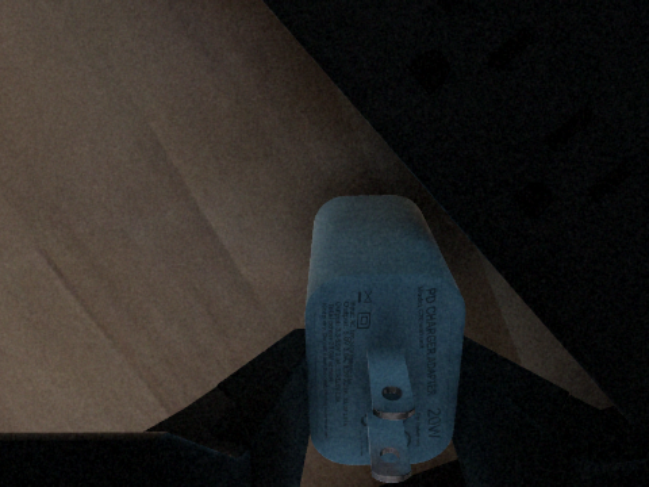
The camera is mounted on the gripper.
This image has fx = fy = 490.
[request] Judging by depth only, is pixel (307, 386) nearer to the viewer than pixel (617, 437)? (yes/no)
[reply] no
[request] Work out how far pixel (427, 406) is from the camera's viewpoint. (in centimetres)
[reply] 9.2
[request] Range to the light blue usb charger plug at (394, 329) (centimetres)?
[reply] 8.5
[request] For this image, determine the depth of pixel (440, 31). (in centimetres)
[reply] 8.0
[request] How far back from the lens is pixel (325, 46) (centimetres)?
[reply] 8.2
